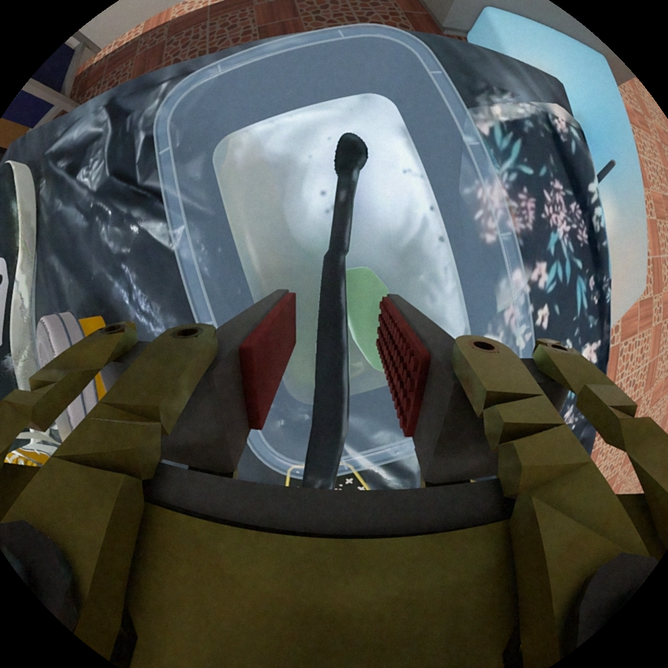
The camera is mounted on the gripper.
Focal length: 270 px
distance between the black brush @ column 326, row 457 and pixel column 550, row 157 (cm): 22.4
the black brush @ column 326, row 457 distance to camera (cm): 10.3
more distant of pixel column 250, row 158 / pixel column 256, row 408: pixel column 250, row 158
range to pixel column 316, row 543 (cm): 1.6
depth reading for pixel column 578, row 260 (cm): 14.0
